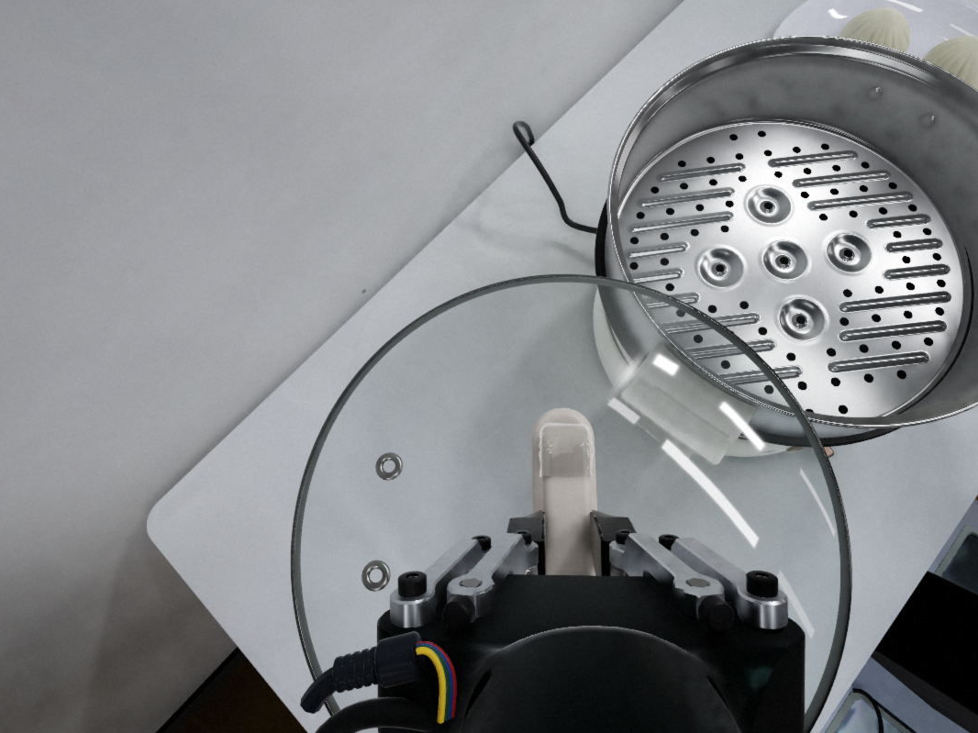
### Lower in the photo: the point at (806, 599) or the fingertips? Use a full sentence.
The point at (806, 599) is lower in the photo.

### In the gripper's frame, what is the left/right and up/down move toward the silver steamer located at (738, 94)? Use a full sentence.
The sideways and vertical offset from the gripper's axis to the silver steamer located at (738, 94) is 14.9cm right and 28.7cm up.

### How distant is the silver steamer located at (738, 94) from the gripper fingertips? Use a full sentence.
From the fingertips, the distance to the silver steamer located at (738, 94) comes to 38.6cm.

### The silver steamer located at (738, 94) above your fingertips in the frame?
Yes.

